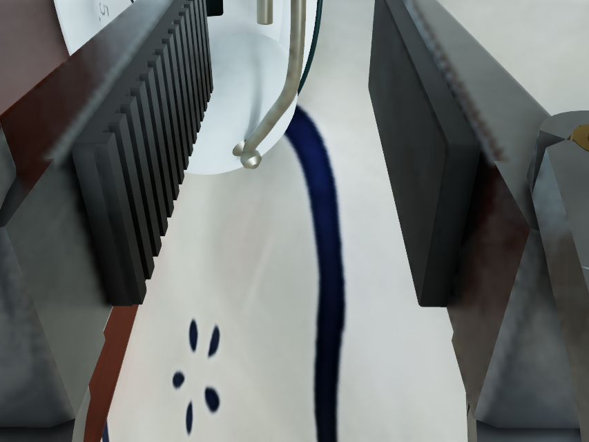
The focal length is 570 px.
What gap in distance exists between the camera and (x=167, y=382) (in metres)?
0.280

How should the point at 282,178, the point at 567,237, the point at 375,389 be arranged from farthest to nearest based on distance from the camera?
the point at 282,178
the point at 375,389
the point at 567,237

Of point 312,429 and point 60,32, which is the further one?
point 60,32

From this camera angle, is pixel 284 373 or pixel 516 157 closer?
pixel 516 157

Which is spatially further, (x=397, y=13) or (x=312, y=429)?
(x=312, y=429)

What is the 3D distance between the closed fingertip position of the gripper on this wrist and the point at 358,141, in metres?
0.077

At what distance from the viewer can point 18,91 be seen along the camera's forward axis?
0.801 feet

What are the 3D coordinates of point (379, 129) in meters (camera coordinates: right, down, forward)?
(0.014, -0.016, 0.096)

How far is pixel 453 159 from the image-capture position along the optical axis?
5.1 centimetres

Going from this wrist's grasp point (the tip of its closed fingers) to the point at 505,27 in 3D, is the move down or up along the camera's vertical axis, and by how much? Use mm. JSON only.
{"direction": "up", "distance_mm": 22}

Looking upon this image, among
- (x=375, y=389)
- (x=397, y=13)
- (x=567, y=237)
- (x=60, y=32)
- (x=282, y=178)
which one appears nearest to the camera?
(x=567, y=237)

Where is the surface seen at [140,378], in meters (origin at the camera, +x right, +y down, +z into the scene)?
(-0.085, 0.087, 0.314)

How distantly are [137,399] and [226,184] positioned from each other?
15.2 cm

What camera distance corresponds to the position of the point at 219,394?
0.234 meters

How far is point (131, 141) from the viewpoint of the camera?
0.061m

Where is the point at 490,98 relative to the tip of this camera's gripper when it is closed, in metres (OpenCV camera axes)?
(0.021, 0.022, -0.049)

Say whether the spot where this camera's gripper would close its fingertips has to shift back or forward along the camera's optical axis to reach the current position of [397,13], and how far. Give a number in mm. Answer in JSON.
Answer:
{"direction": "back", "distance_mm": 22}

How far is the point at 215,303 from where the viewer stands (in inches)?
9.33

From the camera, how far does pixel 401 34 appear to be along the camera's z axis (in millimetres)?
77

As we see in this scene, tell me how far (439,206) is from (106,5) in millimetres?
194

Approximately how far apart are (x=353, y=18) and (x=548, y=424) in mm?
205

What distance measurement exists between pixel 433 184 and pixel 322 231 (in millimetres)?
120

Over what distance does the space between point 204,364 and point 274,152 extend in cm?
10.4

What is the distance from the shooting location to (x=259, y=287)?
19.8 centimetres

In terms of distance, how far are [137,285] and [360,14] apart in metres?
0.192

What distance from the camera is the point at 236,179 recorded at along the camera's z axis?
0.221 m

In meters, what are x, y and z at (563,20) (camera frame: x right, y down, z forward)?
(0.070, -0.052, 0.146)
